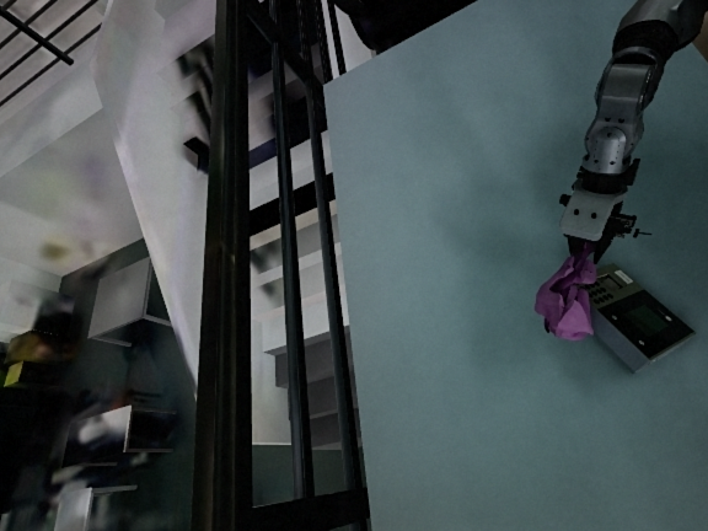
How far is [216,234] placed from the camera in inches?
31.20

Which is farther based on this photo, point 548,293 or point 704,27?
point 704,27

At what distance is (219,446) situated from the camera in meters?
0.618

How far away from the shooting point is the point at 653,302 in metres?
0.588

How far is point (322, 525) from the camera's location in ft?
2.461

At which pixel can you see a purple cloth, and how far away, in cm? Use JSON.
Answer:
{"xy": [552, 298], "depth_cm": 52.2}

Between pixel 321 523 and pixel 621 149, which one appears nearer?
pixel 621 149

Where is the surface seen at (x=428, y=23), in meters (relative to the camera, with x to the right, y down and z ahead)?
(0.287, -0.924, 1.546)

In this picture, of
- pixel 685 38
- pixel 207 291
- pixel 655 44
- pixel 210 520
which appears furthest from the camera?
pixel 207 291

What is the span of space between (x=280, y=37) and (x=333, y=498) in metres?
1.380

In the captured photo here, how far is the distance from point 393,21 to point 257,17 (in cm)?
60.6

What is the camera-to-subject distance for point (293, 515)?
69.3 cm

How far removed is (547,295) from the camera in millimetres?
532

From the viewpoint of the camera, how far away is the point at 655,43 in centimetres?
43.4

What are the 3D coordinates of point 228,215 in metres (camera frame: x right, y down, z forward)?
(-0.246, -0.099, 0.827)

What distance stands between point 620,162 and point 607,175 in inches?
0.78

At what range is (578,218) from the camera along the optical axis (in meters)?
0.481

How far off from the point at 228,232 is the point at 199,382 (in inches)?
11.25
